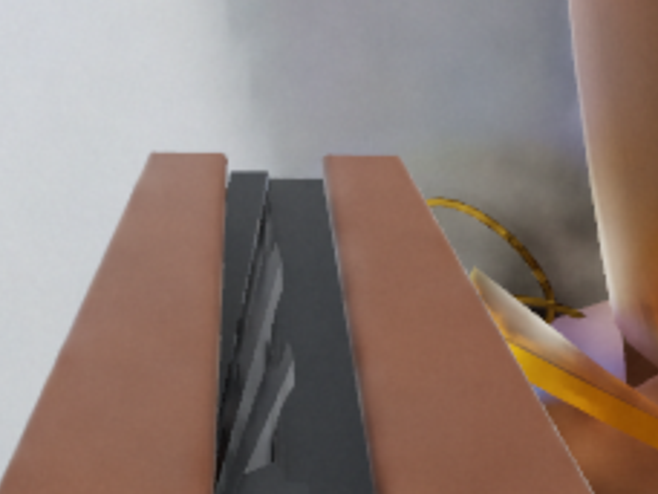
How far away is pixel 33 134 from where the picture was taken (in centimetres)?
25.1

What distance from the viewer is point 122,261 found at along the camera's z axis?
5.0 cm

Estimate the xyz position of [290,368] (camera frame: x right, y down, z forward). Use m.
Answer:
(-0.001, 0.004, 0.043)

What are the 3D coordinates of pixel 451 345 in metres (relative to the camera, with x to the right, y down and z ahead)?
(0.004, 0.004, 0.045)

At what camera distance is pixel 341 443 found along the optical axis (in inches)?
1.57

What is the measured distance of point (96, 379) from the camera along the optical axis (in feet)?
0.135

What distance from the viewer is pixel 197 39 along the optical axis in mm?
242

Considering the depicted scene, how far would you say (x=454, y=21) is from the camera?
0.237 meters

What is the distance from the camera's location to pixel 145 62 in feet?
0.801

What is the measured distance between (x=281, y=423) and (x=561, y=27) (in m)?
0.205

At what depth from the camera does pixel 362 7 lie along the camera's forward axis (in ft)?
0.778
